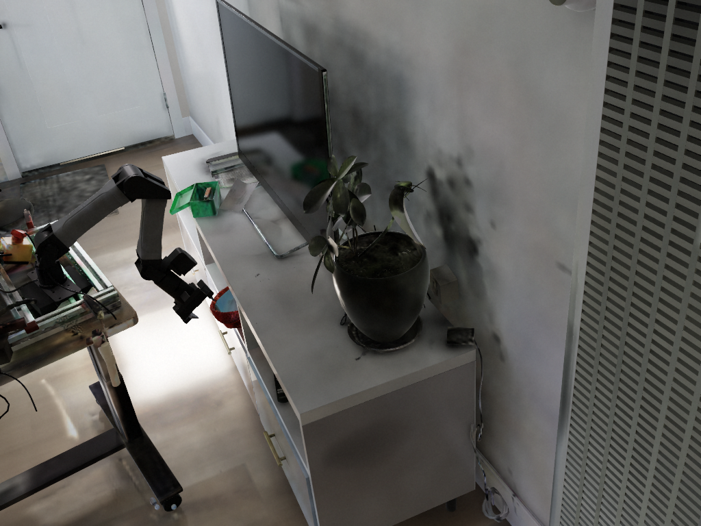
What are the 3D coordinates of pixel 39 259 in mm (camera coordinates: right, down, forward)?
(-794, -10, 1825)

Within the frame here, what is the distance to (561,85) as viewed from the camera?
125.8 cm

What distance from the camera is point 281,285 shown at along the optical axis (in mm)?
2020

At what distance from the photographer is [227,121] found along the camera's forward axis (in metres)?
3.72

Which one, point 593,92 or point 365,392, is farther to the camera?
point 365,392

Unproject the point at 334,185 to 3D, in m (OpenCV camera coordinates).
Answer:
(-0.034, -0.162, 1.492)

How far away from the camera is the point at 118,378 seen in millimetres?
1734

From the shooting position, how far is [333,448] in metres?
1.68

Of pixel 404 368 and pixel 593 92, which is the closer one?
pixel 593 92

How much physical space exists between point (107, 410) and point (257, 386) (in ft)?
2.13

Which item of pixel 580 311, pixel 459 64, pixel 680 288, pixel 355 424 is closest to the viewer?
pixel 680 288

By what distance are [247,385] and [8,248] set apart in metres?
0.84

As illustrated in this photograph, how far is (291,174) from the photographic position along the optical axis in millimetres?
2097

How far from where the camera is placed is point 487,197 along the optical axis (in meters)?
1.60

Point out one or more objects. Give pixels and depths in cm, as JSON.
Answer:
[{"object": "plant", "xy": [362, 264], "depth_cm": 167.8}, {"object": "black television", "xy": [289, 81], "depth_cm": 188.7}, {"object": "thin curved sheet", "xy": [240, 188], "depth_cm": 251.9}, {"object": "drawer", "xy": [279, 440], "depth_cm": 196.6}, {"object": "green open box", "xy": [202, 205], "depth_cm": 238.3}]

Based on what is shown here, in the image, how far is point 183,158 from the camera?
9.325ft

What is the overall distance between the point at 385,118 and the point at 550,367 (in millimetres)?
814

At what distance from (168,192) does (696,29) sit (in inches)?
53.48
